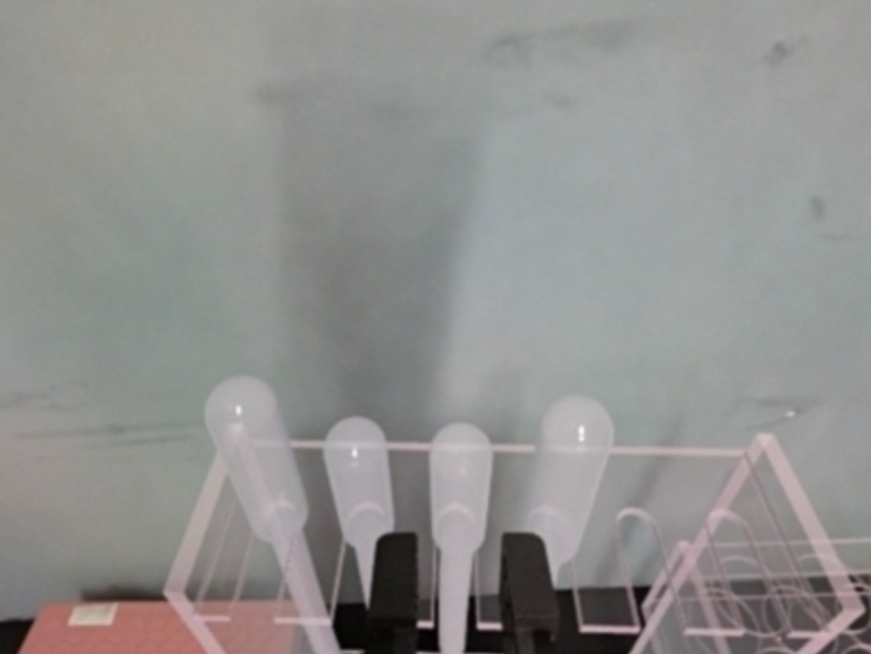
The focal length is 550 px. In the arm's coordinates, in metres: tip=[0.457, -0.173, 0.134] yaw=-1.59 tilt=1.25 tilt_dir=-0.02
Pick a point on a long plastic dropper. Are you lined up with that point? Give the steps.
Long plastic dropper: pixel (278, 500)
Spot straight below the gripper: below the image
Error right in the image ≈ -0.041 m
Error up in the image ≈ 0.017 m
Image right, in the arm's axes = (cos(yaw), sin(yaw)) = (cos(-1.59), sin(-1.59)) = (-0.019, -1.000)
Image up, in the arm's axes = (-sin(yaw), cos(yaw)) = (1.000, -0.019)
Move = error right × image right + error up × image up = -0.041 × (-0.019, -1.000) + 0.017 × (1.000, -0.019) = (0.018, 0.041) m
Target = tip + move = (0.457, -0.173) + (0.018, 0.041) = (0.475, -0.132) m
Distance to move = √(0.018² + 0.041²) = 0.045 m
Lined up (within 0.02 m)? 0.045 ≥ 0.02, so no
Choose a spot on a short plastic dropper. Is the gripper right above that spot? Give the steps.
Short plastic dropper: pixel (450, 520)
Spot straight below the gripper: below the image
Error right in the image ≈ -0.001 m
Error up in the image ≈ 0.013 m
Image right, in the arm's axes = (cos(yaw), sin(yaw)) = (cos(-1.59), sin(-1.59)) = (-0.019, -1.000)
Image up, in the arm's axes = (-sin(yaw), cos(yaw)) = (1.000, -0.019)
Move = error right × image right + error up × image up = -0.001 × (-0.019, -1.000) + 0.013 × (1.000, -0.019) = (0.013, 0.001) m
Target = tip + move = (0.457, -0.173) + (0.013, 0.001) = (0.470, -0.172) m
Distance to move = √(0.013² + 0.001²) = 0.013 m
Lined up (within 0.02 m)? 0.013 < 0.02, so yes
